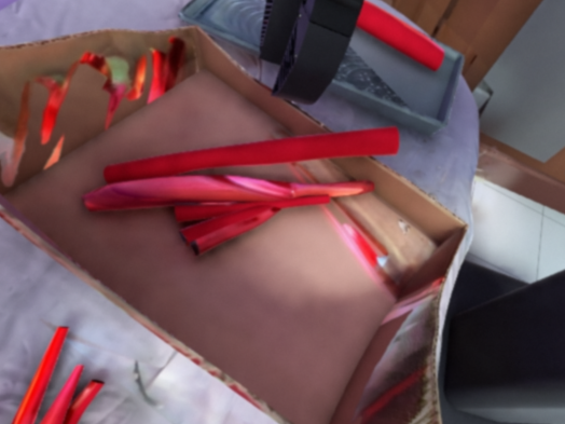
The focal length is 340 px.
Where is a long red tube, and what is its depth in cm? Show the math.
Position in the image: (371, 137)
Opposite edges: (103, 170), (398, 140)
Apparent span = sqrt((398 - 103)^2 + (170 - 140)^2) = 297 px
Real span: about 25.2 cm
Depth = focal length * real span / apparent span = 340 * 25.2 / 297 = 28.8 cm
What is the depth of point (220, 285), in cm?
28.3
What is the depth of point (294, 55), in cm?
20.0
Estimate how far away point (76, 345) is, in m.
0.243
